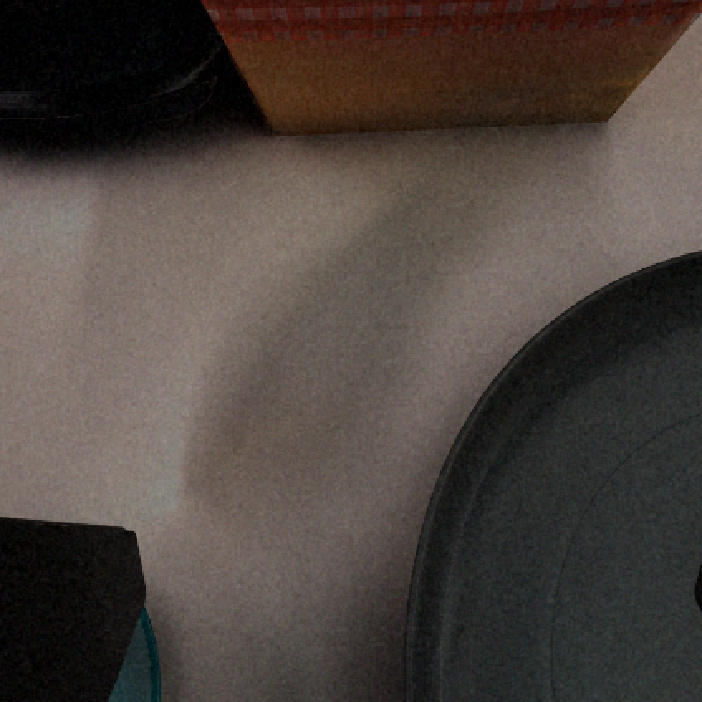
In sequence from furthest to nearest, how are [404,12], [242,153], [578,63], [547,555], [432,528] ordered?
[242,153] > [578,63] > [404,12] > [547,555] > [432,528]

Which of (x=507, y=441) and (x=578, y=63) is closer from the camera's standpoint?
(x=507, y=441)

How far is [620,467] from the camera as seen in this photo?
21.2 centimetres

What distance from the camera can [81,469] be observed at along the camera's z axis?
22.6cm

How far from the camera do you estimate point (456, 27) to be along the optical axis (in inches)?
9.38

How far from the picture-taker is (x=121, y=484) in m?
0.223

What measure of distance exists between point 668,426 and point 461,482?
3.02 inches

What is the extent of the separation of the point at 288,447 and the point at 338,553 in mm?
37

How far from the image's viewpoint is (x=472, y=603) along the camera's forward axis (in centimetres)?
19.4

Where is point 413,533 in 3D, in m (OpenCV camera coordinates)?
(0.019, 0.054, 0.212)

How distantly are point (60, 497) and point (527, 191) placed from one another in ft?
0.659

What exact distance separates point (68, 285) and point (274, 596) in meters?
0.138

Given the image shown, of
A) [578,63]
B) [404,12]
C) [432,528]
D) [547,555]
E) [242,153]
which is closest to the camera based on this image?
[432,528]

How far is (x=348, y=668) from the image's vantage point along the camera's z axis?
0.638 ft

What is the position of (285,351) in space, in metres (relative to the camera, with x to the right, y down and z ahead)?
(-0.022, 0.000, 0.244)

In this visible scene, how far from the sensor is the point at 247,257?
265 mm

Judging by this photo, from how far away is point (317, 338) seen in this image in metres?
0.246

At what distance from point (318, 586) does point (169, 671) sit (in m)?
0.046

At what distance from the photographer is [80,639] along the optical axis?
0.076m

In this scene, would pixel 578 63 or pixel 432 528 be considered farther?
pixel 578 63

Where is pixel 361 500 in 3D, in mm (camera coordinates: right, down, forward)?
(3, 46, 217)

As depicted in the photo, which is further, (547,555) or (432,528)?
(547,555)

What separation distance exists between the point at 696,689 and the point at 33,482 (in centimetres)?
19.8
